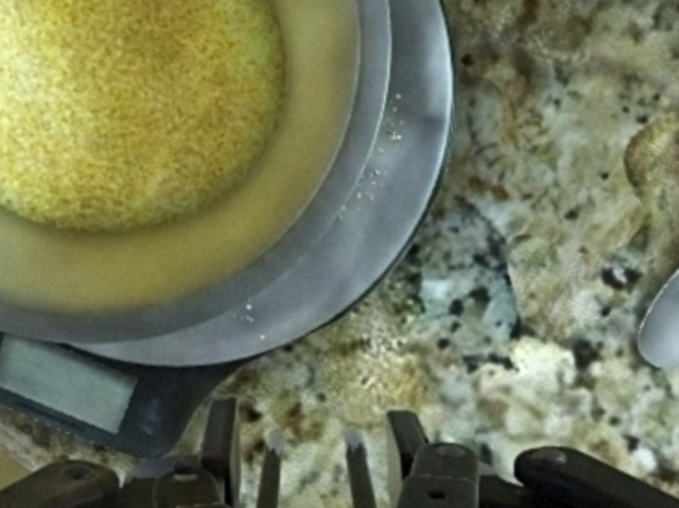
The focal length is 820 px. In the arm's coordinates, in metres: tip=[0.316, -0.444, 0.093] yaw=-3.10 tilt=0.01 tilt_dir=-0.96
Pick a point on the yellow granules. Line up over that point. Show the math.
Yellow granules: at (36, 84)
Where the gripper would land: (315, 369)
Error right in the picture ≈ -0.071 m
Error up in the picture ≈ 0.089 m
Picture right, in the arm's axes = (cos(yaw), sin(yaw)) = (cos(-3.10), sin(-3.10)) = (-0.999, -0.042)
Picture up, in the arm's axes = (-sin(yaw), cos(yaw)) = (0.042, -0.999)
Move = error right · picture right + error up · picture up = -0.071 · (-0.999, -0.042) + 0.089 · (0.042, -0.999) = (0.075, -0.086) m
New position = tip + move = (0.316, -0.444) + (0.075, -0.086) = (0.391, -0.530) m
Length of the move = √(0.075² + (-0.086)²) = 0.114 m
Lined up before moving (within 0.02 m)? 0.114 ≥ 0.02, so no
